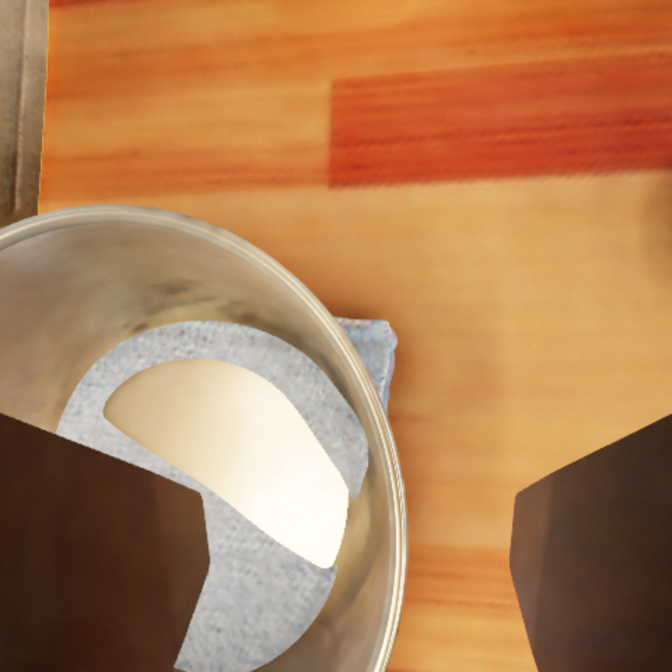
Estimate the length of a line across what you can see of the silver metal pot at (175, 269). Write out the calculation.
Physical size ≈ 10.0 cm
Edge pixels: (1, 229), (405, 593)
Size in the image = √((405 - 1)² + (593 - 229)²) = 544 px
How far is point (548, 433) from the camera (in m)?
0.148
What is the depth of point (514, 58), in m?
0.157
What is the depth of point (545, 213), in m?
0.153
